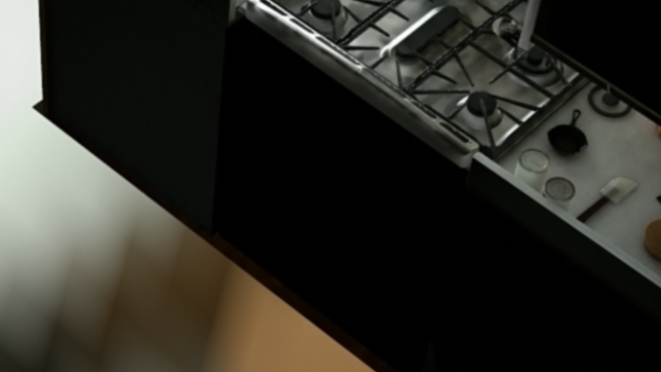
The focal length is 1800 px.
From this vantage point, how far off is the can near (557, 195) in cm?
409
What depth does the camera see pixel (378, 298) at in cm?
481
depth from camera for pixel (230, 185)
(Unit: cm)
501
